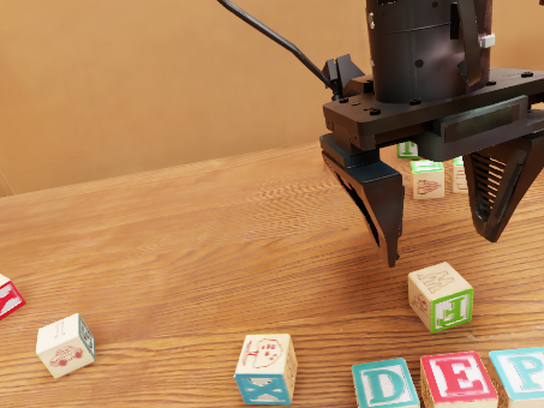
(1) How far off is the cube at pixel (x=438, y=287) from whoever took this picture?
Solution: About 0.259 metres
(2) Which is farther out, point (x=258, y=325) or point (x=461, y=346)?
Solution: Point (x=258, y=325)
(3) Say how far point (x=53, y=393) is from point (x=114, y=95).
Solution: About 0.473 metres
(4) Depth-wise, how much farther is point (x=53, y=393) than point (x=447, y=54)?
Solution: About 0.104 metres
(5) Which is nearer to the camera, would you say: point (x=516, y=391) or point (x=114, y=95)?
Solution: Point (x=516, y=391)
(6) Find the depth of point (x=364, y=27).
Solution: About 0.555 metres
